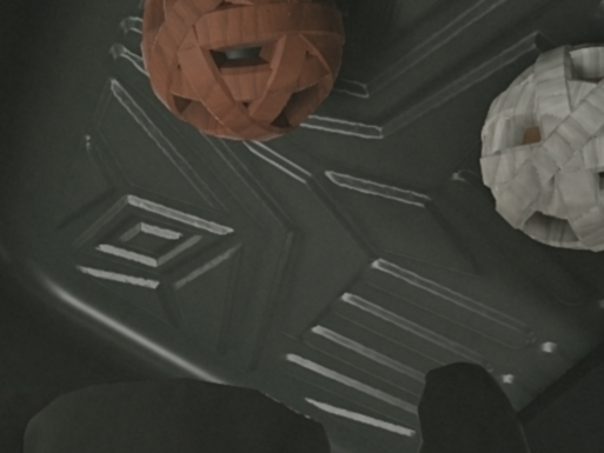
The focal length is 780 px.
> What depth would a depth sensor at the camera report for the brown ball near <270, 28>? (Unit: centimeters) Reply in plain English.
14.5 centimeters from the camera.
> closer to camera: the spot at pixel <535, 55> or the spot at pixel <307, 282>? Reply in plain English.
That's the spot at pixel <535, 55>.
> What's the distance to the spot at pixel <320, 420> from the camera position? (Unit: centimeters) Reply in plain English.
27.7 centimeters or so.
